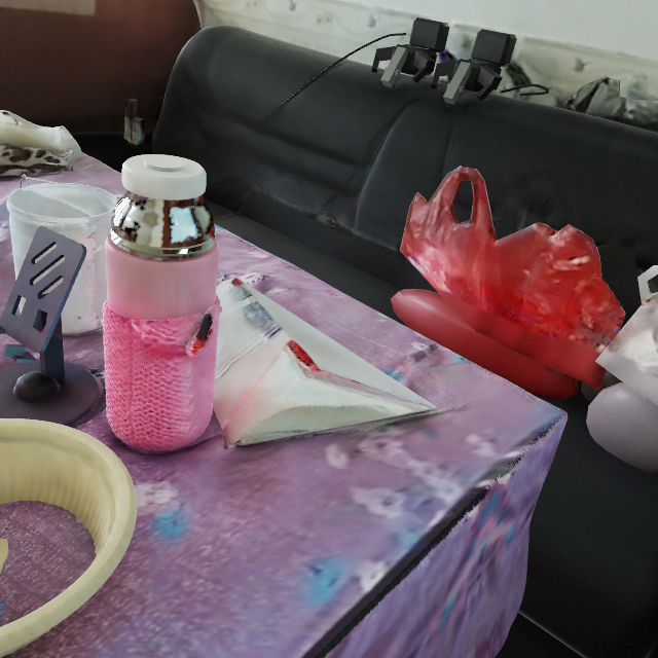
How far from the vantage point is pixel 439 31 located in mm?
1543

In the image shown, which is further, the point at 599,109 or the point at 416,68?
the point at 416,68

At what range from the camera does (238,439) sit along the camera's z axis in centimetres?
44.2

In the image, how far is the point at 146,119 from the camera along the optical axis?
7.067ft

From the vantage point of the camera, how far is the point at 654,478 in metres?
1.01

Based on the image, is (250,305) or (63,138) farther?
(63,138)

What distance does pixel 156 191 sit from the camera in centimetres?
34.2

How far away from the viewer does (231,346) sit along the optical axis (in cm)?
50.5

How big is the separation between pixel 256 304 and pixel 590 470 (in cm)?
73.4

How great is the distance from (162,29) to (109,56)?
8.58 inches

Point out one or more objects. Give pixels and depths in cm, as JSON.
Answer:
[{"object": "beige bowl", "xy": [97, 473], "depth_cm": 34.9}, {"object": "pink thermos", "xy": [157, 316], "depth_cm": 37.0}, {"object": "white packet", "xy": [279, 354], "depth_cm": 48.0}, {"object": "dark grey stand", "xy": [49, 391], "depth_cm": 44.6}, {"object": "leopard print fabric", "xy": [49, 161], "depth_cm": 86.0}]

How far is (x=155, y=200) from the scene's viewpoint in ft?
1.14

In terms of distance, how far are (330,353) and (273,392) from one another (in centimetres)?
6.3

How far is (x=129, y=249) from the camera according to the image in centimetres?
35.7

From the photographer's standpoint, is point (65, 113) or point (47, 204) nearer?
point (47, 204)

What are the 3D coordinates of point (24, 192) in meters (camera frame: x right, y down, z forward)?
(-0.260, -0.116, 0.521)

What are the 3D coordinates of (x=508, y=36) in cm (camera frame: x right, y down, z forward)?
(42.4, -69.1, 144.7)
